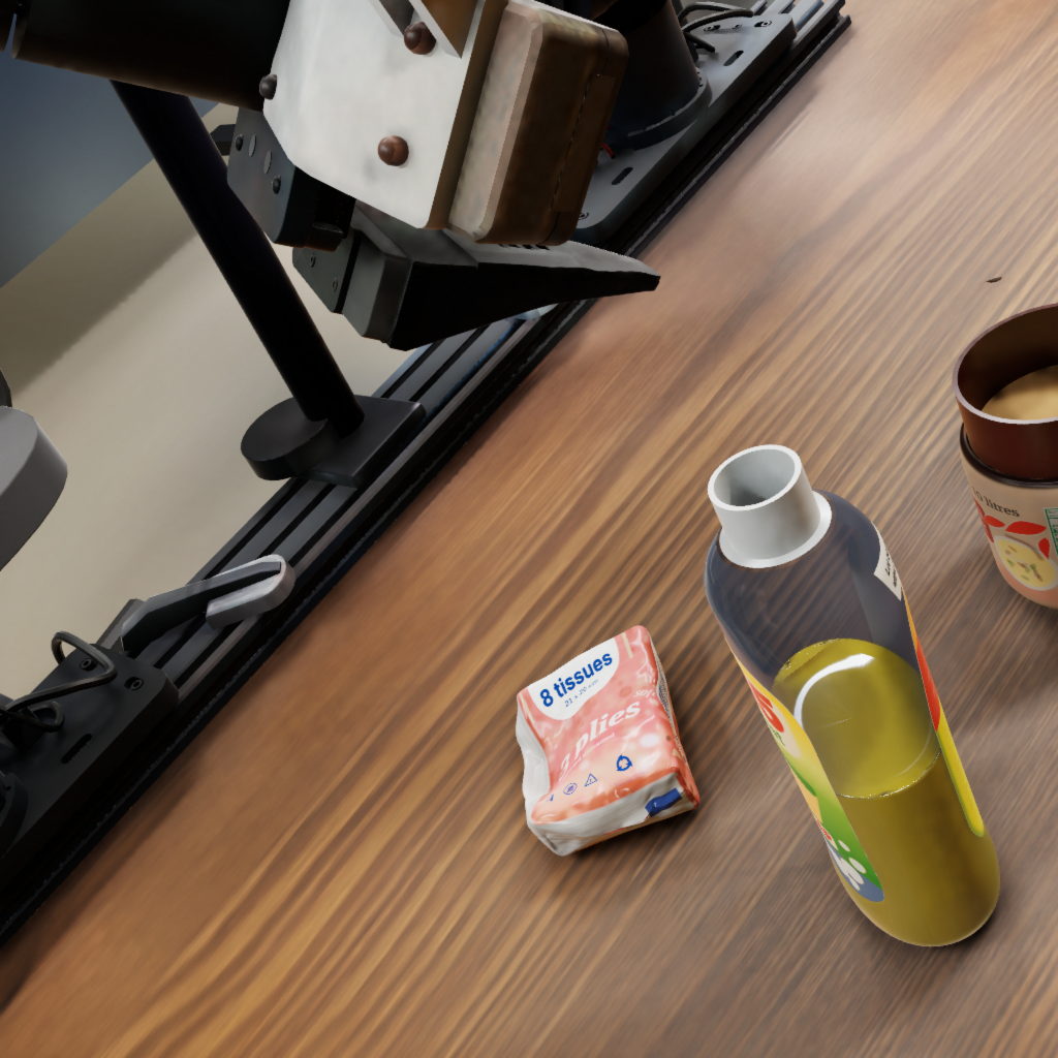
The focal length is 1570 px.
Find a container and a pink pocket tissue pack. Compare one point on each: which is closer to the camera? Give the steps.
Container: at (822, 690), depth ≈ 37.3 cm
Pink pocket tissue pack: at (582, 766), depth ≈ 51.5 cm
Compare the depths: 37.3 < 51.5
Closer: container
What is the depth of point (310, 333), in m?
0.698
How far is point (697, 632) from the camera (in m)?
0.576
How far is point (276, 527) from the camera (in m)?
0.709
